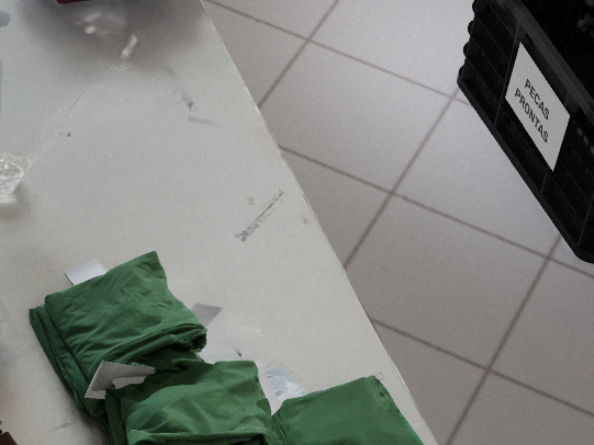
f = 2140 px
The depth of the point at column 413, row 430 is 2.36 meters.
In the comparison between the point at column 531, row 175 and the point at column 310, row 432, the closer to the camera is the point at column 310, row 432.
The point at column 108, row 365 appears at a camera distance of 2.35 meters.
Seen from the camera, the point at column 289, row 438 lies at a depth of 2.36 meters.
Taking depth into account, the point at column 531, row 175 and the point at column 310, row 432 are 1.70 meters apart.
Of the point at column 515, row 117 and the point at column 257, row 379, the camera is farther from the point at column 515, row 117.
